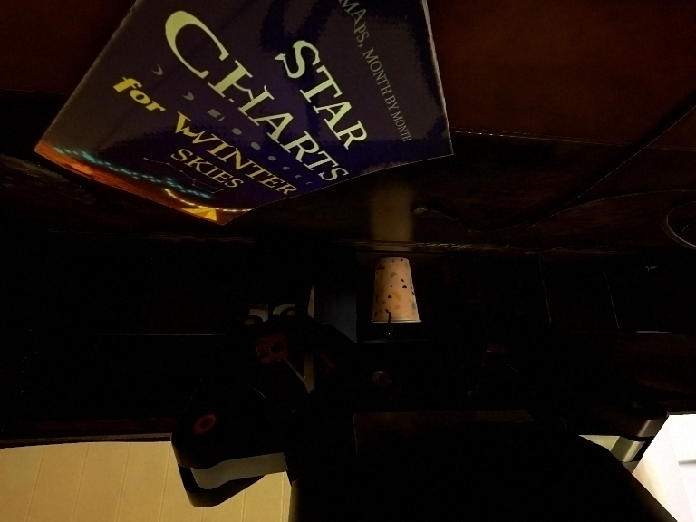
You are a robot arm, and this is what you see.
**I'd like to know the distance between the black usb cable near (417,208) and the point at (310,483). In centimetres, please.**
22.7 centimeters

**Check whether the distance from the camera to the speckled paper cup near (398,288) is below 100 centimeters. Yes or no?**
yes

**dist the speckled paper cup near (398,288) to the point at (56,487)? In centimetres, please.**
81.0 centimeters

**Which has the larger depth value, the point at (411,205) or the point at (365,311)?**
the point at (365,311)

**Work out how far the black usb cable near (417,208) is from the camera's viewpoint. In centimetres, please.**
24.0 centimeters

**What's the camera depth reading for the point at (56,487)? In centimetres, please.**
49.4 centimeters

